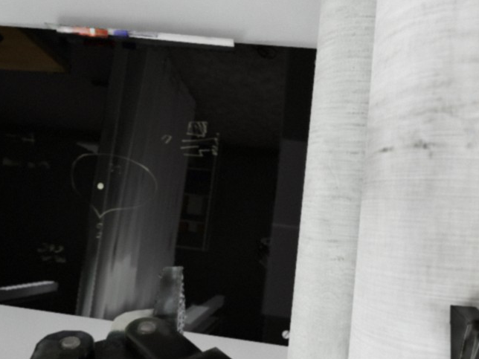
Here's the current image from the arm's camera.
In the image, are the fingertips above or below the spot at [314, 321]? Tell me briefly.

In the image, the fingertips are above the spot at [314, 321].

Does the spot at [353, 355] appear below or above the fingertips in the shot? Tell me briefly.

The spot at [353, 355] appears below the fingertips in the shot.

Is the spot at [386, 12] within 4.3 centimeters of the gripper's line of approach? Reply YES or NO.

NO

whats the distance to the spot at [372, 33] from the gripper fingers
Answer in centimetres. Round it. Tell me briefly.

I'd put it at 16 centimeters.

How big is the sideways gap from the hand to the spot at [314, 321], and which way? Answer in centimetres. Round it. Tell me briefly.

3 centimeters right to line up with the spot at [314, 321].

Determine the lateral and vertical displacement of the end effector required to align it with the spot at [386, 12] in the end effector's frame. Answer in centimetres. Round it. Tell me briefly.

Shift 3 centimeters right and 9 centimeters up.

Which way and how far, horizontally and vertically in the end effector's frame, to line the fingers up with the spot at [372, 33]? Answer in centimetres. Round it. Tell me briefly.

Shift 6 centimeters right and 9 centimeters up.

